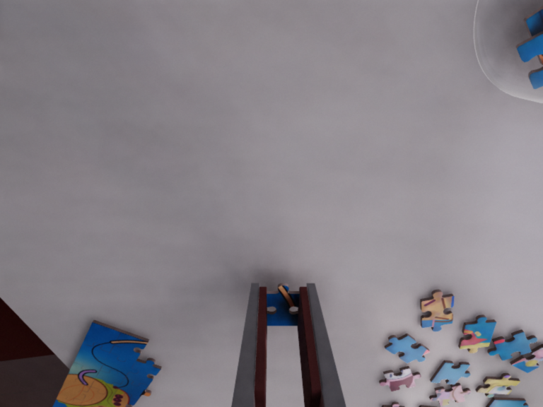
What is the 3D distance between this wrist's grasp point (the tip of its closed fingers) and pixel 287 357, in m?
0.06

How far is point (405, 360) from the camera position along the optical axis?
0.526 feet

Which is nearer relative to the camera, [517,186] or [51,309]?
[517,186]

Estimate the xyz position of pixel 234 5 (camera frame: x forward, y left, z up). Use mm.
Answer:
(82, 10, 56)

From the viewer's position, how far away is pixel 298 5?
82mm

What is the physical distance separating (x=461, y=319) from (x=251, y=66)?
0.15m

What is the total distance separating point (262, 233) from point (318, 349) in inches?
1.89

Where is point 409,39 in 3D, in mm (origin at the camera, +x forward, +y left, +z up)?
(85, -41, 49)

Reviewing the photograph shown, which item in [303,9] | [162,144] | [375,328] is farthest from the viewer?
[375,328]

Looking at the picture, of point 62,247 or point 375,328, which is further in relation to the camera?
point 375,328

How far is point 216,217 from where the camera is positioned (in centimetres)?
11.7

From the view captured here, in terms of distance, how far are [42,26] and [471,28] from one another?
125 millimetres

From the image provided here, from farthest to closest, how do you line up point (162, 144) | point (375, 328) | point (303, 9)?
point (375, 328) → point (162, 144) → point (303, 9)

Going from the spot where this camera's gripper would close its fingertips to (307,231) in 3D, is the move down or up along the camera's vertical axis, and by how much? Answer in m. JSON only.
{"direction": "up", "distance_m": 0.033}

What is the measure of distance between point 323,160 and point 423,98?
0.04 meters

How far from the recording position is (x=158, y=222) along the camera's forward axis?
0.12 m

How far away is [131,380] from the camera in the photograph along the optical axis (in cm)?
17.3

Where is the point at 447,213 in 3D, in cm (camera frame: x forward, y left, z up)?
(11.5, -7.0, -0.4)

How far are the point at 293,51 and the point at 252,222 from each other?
0.209ft

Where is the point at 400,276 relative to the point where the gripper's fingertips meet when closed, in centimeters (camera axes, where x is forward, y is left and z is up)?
(0.7, -5.4, 1.1)

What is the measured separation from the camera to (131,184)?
11.0 centimetres

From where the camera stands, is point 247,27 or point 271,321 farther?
point 271,321

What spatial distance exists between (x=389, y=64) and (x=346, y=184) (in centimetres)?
4.2

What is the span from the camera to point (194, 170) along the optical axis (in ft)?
0.35

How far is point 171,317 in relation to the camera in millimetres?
148

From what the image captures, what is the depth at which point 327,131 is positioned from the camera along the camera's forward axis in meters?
0.10

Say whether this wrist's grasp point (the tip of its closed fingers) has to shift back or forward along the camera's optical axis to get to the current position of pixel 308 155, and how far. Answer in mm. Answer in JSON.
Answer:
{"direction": "back", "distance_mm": 22}
